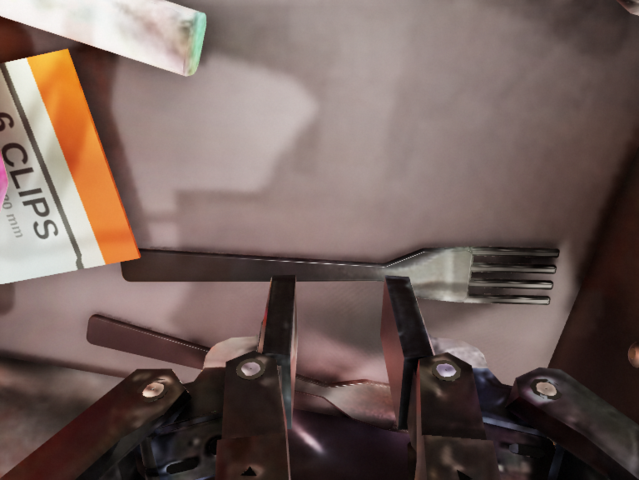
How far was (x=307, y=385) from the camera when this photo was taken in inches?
8.68

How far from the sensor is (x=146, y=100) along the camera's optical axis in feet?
0.600

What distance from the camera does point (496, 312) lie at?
0.207 metres

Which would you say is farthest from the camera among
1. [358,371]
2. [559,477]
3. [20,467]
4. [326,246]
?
[358,371]

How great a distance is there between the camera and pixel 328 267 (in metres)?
0.200

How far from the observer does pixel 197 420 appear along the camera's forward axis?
10.6cm

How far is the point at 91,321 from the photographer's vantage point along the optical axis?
21.4 cm

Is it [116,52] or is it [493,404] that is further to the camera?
[116,52]

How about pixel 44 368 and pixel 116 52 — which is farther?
pixel 44 368

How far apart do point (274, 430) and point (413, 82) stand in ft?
0.404

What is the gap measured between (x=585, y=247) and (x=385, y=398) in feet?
0.313

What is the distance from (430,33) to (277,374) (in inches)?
4.66

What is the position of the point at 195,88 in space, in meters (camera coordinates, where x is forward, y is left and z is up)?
(0.181, 0.041, 0.050)

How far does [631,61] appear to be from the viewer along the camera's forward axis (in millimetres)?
171

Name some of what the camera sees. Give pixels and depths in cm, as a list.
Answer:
- fork (430,282): 20.0 cm

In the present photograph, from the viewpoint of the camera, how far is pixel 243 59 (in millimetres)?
176

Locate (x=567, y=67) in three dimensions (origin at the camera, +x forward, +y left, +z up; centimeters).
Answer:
(17.3, -7.9, 5.5)
